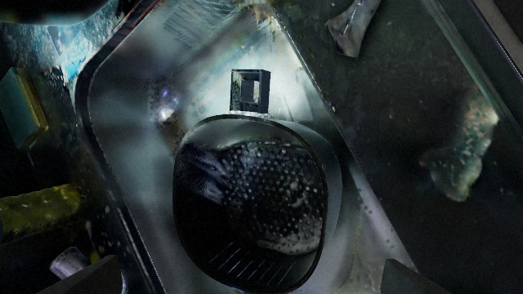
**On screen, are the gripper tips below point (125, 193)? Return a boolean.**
True.

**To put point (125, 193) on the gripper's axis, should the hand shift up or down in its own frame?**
Down.

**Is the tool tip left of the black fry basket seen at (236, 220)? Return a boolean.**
False

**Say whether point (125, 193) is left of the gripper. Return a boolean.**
True

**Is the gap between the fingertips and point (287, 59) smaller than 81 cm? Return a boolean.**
True

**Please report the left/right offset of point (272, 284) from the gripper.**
0.7 in to the right.

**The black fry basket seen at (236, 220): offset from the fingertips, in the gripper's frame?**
1.4 in to the left, then 8.7 in down, then 14.0 in forward.

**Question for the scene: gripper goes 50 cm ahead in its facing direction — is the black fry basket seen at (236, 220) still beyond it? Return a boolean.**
False

